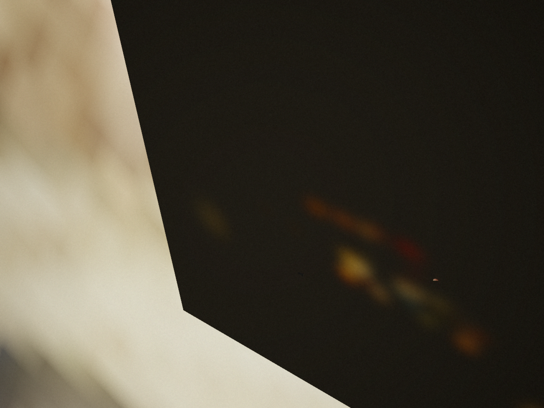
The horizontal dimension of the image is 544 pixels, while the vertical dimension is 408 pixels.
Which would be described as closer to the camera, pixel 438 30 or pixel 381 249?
pixel 438 30

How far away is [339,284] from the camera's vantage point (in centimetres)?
279.5

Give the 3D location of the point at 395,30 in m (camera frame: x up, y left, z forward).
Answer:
(0.539, -0.385, 1.925)

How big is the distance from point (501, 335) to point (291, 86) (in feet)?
4.03

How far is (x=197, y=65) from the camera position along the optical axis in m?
2.60

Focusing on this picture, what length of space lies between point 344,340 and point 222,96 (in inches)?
51.55

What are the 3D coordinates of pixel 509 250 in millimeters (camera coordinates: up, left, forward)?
(-156, -806, 2102)

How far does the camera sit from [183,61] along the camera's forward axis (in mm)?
2640

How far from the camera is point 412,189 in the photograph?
7.302ft

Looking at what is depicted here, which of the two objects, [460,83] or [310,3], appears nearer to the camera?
[460,83]

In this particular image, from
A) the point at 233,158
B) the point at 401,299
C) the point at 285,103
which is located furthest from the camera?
the point at 233,158

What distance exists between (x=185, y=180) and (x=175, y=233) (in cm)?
47.0

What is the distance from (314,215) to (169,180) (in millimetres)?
932

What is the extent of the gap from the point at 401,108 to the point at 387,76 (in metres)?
0.12

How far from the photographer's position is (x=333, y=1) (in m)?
2.01

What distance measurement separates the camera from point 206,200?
122.23 inches

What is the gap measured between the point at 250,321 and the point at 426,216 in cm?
154.0

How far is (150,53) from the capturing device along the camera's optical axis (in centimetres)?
275.1

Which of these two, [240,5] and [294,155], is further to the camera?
[294,155]

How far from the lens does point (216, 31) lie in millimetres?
2420

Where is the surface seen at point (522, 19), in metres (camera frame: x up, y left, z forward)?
(0.497, -0.674, 1.668)

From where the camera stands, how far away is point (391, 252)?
2471 millimetres

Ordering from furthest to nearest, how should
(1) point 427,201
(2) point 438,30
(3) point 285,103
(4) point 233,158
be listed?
(4) point 233,158 > (3) point 285,103 > (1) point 427,201 > (2) point 438,30
